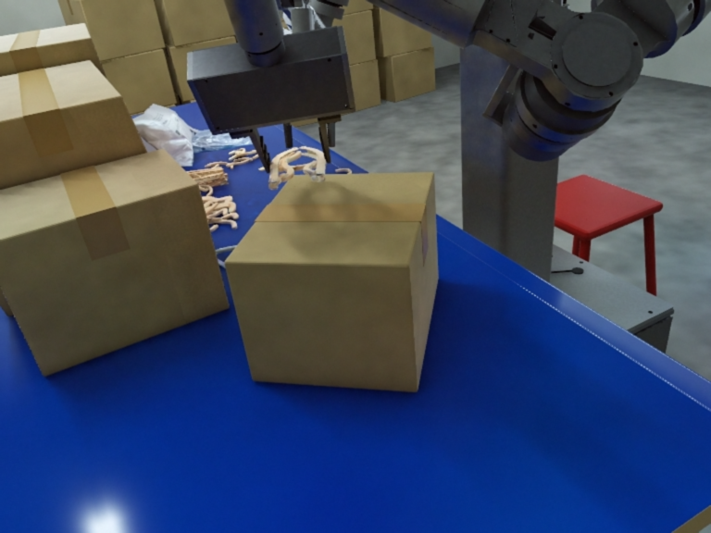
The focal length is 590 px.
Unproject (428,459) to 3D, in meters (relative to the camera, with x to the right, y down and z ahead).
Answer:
(0.073, 0.195, 0.598)

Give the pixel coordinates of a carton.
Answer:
(137, 253)

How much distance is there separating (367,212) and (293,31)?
0.657 metres

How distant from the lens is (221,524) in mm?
558

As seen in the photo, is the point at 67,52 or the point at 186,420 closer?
the point at 186,420

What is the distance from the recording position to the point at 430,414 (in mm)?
652

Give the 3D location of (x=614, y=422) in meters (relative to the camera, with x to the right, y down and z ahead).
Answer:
(0.268, 0.161, 0.613)

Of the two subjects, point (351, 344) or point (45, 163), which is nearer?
point (351, 344)

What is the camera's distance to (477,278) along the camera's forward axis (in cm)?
87.7

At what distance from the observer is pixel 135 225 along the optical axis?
0.760 m

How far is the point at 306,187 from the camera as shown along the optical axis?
0.806 metres

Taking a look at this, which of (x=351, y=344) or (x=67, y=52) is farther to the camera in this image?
(x=67, y=52)

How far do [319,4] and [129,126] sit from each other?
739 mm

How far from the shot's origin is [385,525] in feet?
1.767

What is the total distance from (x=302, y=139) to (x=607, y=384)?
1.090 metres

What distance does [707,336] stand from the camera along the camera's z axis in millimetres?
1854

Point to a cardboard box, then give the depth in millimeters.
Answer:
(73, 108), 848 millimeters

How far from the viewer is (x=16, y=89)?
1005 millimetres

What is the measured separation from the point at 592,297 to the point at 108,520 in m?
1.136
